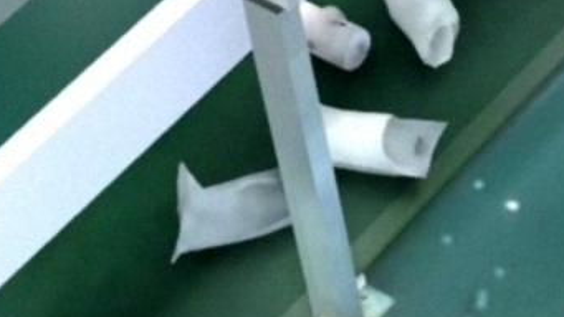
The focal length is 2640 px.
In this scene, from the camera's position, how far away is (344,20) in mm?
2655

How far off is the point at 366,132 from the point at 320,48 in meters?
0.150

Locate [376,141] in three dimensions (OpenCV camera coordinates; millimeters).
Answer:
(90, -17, 2528)

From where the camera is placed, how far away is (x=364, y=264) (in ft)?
8.180

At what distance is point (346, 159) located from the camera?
2.540 m

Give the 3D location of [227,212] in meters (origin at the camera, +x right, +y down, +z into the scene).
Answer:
(-0.051, 0.051, 2.496)

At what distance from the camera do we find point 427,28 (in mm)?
2616

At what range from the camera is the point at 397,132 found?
8.319ft

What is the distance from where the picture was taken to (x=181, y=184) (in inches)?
99.46

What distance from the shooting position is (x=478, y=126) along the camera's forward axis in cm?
258.9

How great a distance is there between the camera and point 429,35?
102.63 inches

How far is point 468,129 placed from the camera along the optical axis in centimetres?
258.8

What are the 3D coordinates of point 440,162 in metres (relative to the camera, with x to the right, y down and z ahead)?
(0.154, 0.004, 2.564)
